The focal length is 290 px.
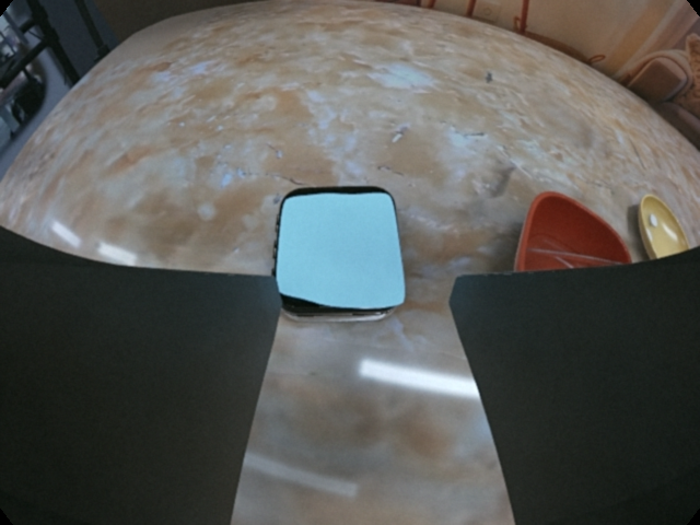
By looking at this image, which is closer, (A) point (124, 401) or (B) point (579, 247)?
(A) point (124, 401)

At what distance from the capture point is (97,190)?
0.20 metres

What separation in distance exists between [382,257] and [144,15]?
751 millimetres

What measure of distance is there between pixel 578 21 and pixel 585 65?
8.9 cm

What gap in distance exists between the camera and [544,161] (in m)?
0.21

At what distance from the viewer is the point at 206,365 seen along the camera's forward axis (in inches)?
1.64

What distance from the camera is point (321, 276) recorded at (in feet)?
0.46

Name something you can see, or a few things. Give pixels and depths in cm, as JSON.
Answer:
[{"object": "pill box", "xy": [352, 264], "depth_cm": 14.3}, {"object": "metal tweezers", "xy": [563, 255], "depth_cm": 14.3}, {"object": "yellow round dish", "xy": [673, 232], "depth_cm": 17.4}]

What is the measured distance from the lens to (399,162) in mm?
200

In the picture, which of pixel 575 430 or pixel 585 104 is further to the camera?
pixel 585 104

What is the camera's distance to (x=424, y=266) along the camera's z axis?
0.551ft

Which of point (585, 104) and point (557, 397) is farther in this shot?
point (585, 104)

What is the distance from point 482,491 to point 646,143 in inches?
19.29

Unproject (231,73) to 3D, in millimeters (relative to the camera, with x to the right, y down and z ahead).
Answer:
(-130, -207, 259)

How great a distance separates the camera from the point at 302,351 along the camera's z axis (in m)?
0.15

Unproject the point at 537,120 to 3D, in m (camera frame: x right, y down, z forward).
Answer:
(0.191, -0.144, 0.233)

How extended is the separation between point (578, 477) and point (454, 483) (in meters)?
0.13

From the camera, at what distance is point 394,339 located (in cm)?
15.1
